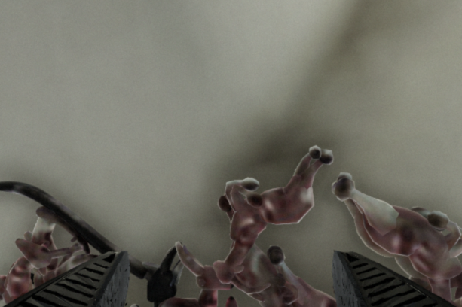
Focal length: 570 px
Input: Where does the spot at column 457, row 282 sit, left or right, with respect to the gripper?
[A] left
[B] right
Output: [B] right
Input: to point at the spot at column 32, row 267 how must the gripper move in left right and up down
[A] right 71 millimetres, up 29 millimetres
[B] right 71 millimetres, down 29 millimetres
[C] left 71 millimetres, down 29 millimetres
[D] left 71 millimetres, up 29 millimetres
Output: [C] left 71 millimetres, down 29 millimetres
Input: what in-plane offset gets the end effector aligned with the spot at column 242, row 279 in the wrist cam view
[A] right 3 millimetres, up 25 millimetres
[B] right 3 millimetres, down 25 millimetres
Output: [B] right 3 millimetres, down 25 millimetres
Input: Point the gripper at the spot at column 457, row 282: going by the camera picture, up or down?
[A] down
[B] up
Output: [A] down
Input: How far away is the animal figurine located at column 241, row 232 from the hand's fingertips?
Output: 23 millimetres
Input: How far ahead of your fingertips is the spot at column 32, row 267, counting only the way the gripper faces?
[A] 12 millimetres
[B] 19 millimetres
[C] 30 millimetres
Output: [C] 30 millimetres
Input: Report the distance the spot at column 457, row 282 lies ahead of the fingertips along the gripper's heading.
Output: 6 millimetres
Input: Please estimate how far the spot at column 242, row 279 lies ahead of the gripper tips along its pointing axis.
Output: 19 millimetres
